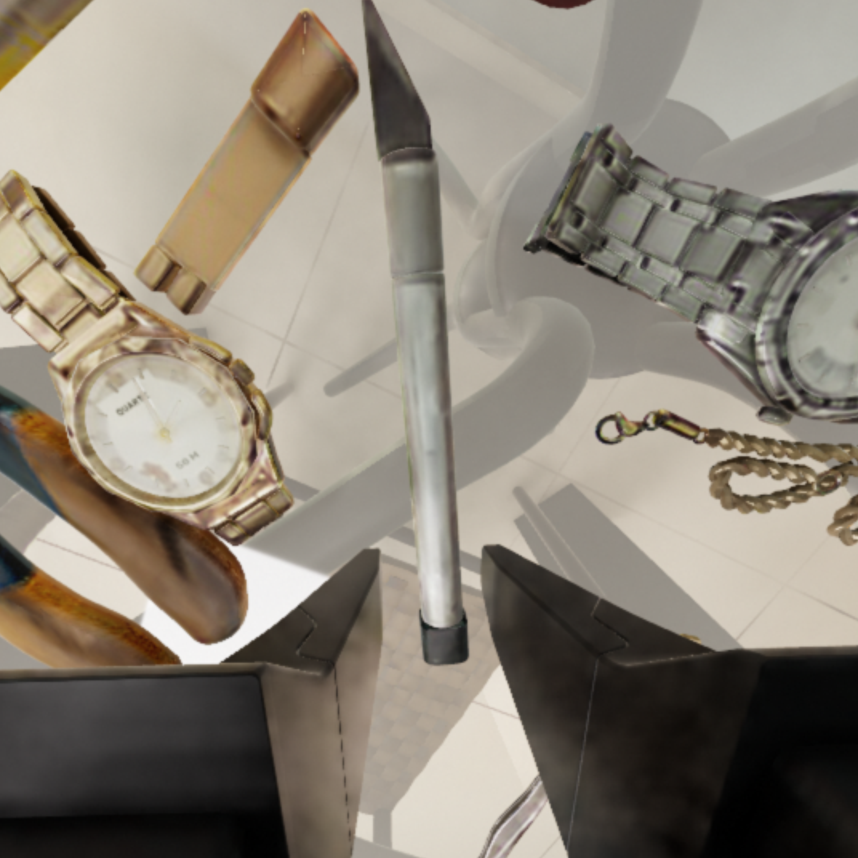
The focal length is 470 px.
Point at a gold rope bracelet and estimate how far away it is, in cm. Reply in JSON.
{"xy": [765, 445], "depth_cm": 12.8}
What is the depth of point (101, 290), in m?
0.105
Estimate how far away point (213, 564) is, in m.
0.129
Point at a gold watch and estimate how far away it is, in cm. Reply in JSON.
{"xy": [144, 424], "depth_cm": 11.2}
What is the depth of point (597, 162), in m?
0.096
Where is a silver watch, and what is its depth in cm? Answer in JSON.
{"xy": [813, 328], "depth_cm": 10.1}
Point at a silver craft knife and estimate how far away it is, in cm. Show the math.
Pixel: (423, 336)
Opposite edges: (397, 53), (454, 663)
Size in the image = sqrt((454 - 397)^2 + (663 - 53)^2) = 613 px
Real size ≈ 14.9 cm
Distance from the camera = focal length * real size / size in the image = 470 * 14.9 / 613 = 11.4 cm
